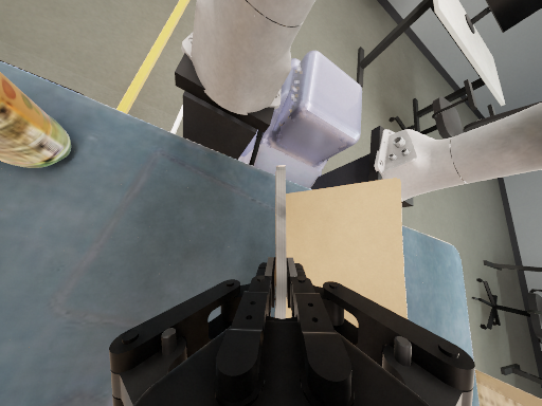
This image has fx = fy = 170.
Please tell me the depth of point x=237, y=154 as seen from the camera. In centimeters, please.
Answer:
Estimated at 44.2 centimeters.
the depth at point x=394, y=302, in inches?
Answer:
Maybe 6.5 inches.
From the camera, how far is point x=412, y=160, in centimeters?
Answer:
The camera is 41.2 centimeters from point x=412, y=160.
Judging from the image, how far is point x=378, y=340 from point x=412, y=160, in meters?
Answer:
The distance is about 0.476 meters.
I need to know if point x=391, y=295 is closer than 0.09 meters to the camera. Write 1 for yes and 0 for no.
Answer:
0
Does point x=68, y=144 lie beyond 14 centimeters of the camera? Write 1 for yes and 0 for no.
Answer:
1
